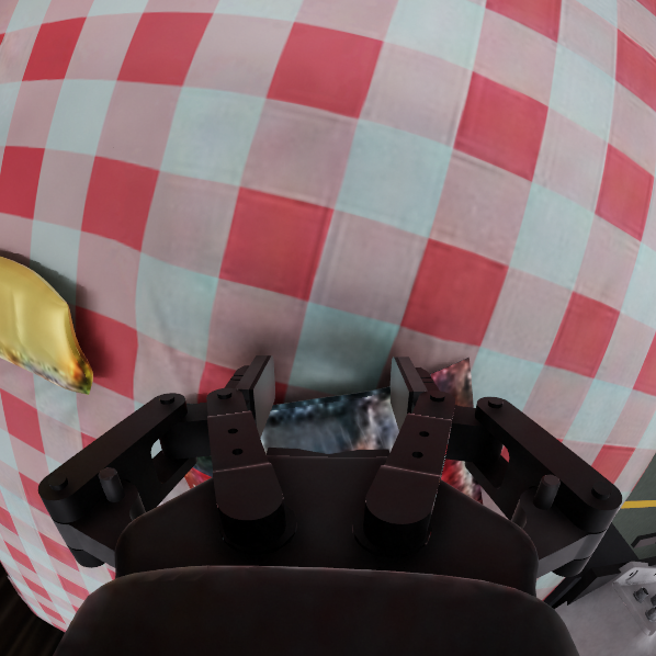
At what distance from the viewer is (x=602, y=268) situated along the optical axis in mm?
145

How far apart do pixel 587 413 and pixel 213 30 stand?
0.922 ft

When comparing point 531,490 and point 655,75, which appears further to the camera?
point 655,75

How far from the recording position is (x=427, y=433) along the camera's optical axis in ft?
0.27

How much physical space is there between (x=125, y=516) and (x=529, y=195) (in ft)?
0.61

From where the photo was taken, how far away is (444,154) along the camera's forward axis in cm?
13.4

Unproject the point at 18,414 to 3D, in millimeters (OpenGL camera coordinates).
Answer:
(-216, -61, -180)

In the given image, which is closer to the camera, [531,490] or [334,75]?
[531,490]

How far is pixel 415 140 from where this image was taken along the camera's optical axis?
0.13m

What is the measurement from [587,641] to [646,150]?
0.41 m

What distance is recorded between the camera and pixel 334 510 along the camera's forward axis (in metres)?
0.07

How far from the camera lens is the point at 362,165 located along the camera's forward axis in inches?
5.36

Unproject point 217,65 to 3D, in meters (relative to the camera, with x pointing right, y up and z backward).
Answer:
(-0.049, 0.115, -0.123)

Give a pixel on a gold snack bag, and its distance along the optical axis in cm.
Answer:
(15, 320), 13.7 cm

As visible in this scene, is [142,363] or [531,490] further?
[142,363]

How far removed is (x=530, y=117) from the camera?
0.413 ft

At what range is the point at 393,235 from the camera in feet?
0.47

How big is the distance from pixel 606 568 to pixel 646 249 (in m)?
0.31
